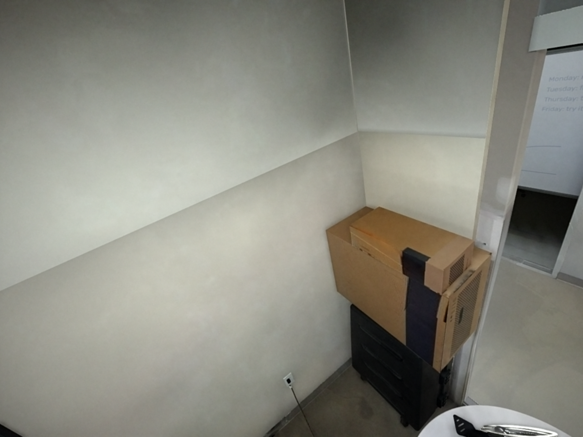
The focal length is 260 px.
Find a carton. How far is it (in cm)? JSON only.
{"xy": [452, 254], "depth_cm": 100.1}
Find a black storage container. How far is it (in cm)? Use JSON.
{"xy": [406, 386], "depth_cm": 159.0}
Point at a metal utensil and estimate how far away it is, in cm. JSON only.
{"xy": [552, 433], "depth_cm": 112.6}
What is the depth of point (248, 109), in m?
1.11
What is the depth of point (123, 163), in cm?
92.7
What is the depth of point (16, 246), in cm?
84.1
